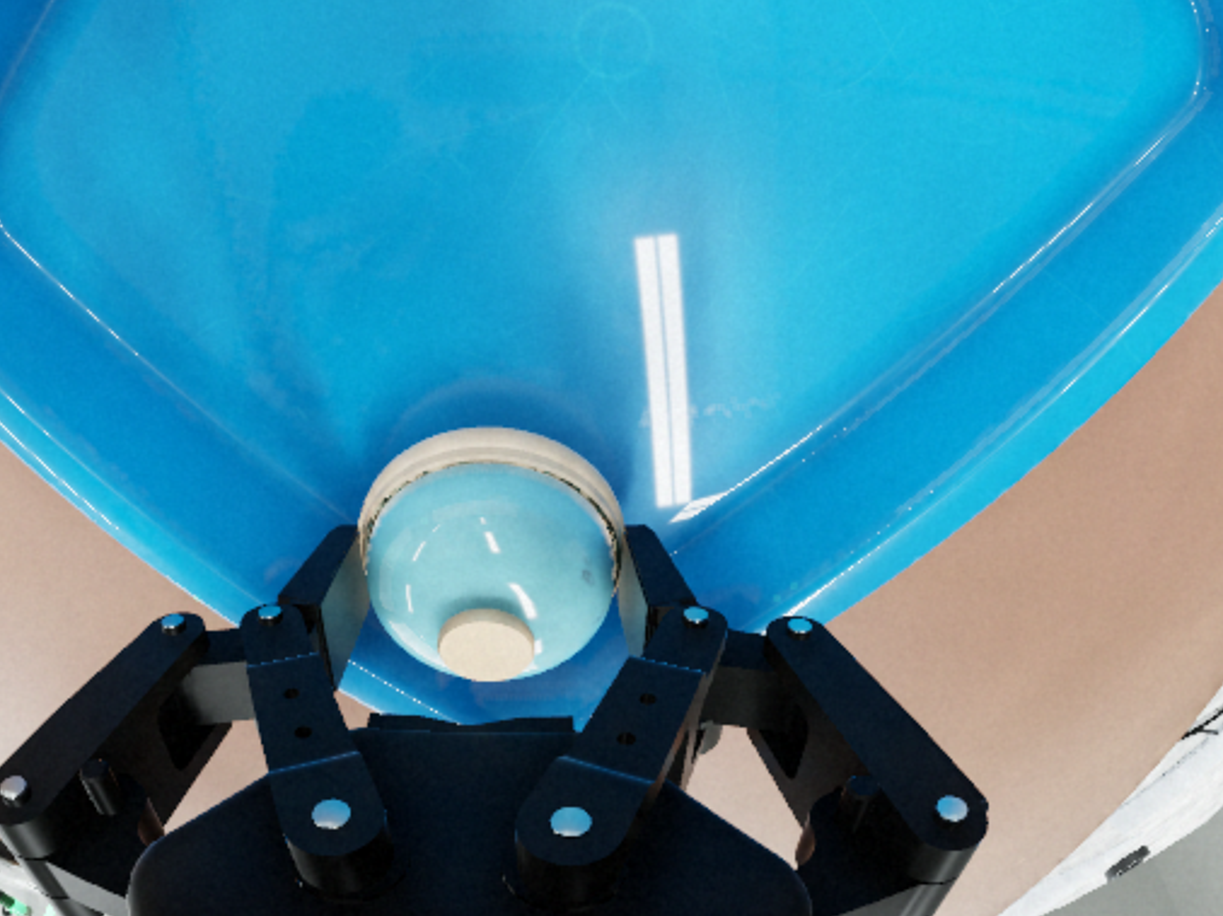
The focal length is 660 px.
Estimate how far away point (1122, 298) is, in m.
0.113
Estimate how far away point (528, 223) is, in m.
0.135
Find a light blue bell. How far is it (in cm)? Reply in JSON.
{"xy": [503, 552], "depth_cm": 13.0}
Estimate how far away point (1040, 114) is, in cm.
11.8
